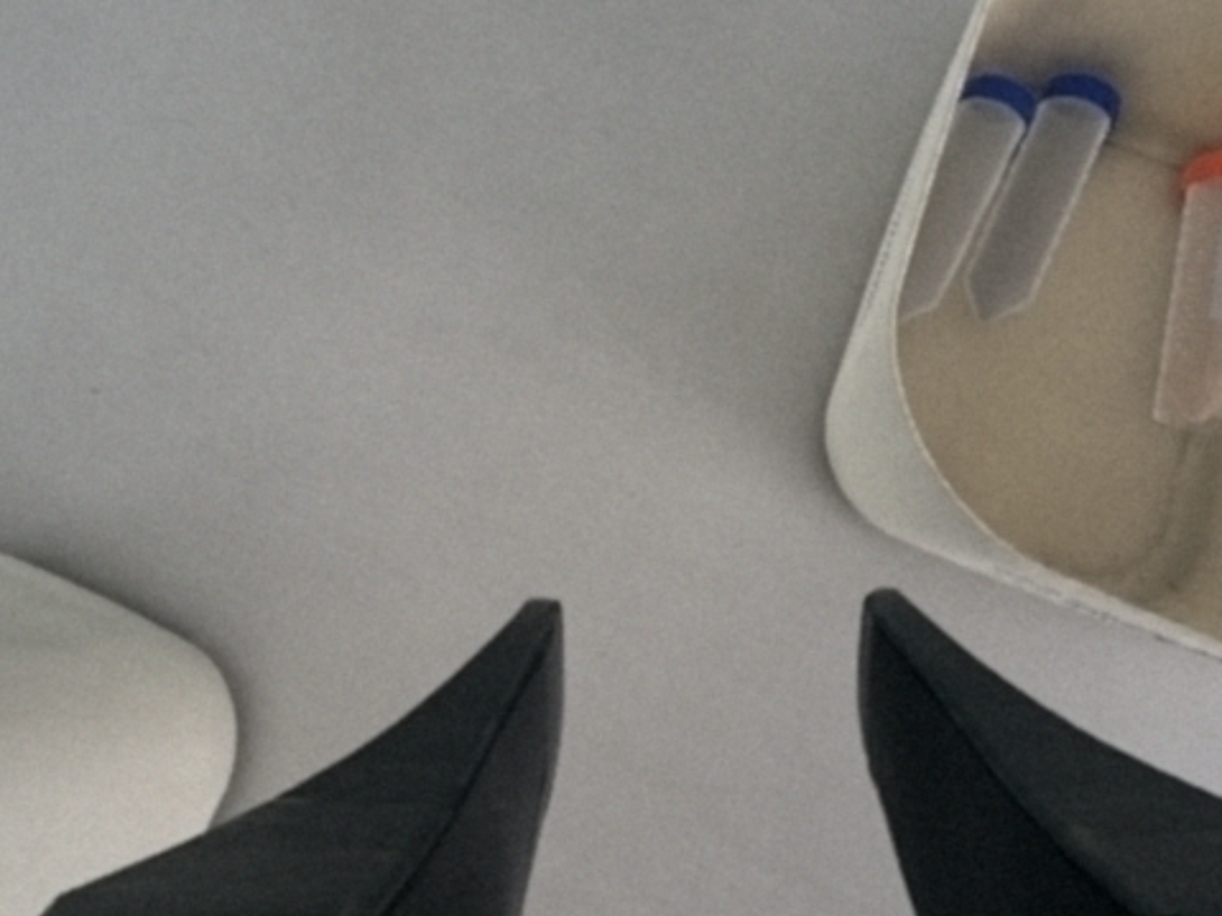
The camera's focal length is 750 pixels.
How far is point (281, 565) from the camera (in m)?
0.301
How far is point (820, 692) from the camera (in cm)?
29.2
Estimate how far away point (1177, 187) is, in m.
0.345
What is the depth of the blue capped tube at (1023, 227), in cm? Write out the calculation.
Actual size ~ 10.4 cm
Endpoints: (981, 321), (1082, 99)
Apparent size = sqrt((1082 - 981)**2 + (321 - 99)**2) = 244 px
Distance from the camera = focal length * actual size / apparent size = 750 * 10.4 / 244 = 32.0 cm
